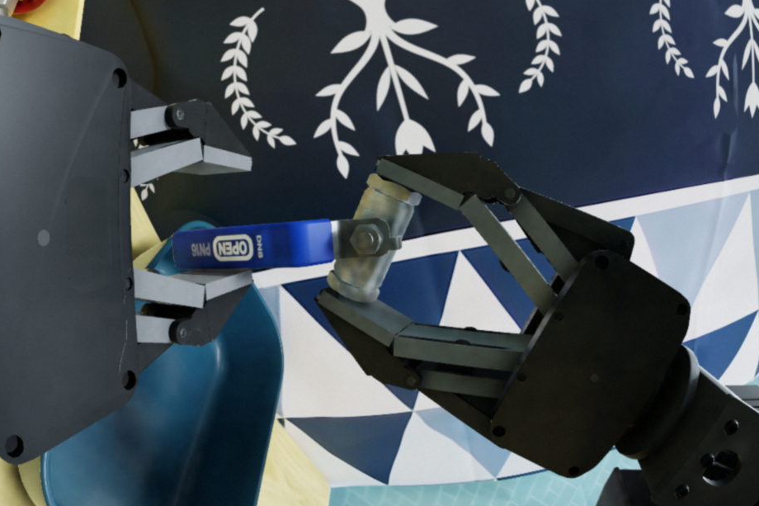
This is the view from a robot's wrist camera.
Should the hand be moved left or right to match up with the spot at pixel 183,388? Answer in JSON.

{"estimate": "left"}

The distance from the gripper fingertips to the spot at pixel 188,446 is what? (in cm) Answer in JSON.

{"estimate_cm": 21.2}

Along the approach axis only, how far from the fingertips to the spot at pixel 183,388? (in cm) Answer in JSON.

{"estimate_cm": 7.9}

